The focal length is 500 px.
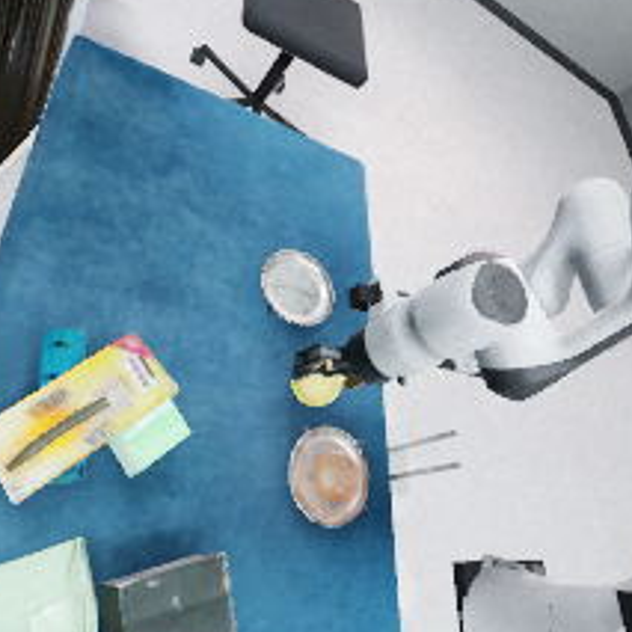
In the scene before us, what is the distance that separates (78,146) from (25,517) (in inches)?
19.44

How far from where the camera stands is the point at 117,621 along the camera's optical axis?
501 millimetres

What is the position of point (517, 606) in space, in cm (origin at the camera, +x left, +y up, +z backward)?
(-28.7, -40.2, -73.1)

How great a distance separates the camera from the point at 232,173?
0.87 meters

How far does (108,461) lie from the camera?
611 millimetres

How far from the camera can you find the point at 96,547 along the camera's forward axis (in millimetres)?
577

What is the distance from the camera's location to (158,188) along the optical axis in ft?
2.55

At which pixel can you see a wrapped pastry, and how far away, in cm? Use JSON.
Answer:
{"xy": [333, 473], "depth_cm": 72.0}

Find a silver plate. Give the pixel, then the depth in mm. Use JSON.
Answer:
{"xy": [289, 271], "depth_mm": 856}

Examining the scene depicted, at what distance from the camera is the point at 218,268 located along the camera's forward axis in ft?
2.57

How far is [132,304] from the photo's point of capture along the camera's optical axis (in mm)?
692

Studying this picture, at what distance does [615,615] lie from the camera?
617 millimetres

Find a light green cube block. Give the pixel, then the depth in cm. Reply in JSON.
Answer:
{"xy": [129, 446], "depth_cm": 56.4}

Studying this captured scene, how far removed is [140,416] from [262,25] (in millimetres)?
1257

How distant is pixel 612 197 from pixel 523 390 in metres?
0.38

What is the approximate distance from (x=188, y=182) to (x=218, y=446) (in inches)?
16.46

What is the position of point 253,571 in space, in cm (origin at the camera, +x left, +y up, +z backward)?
(7.7, -31.2, -65.8)

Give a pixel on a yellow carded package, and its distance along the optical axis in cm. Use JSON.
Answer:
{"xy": [34, 455], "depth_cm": 53.0}
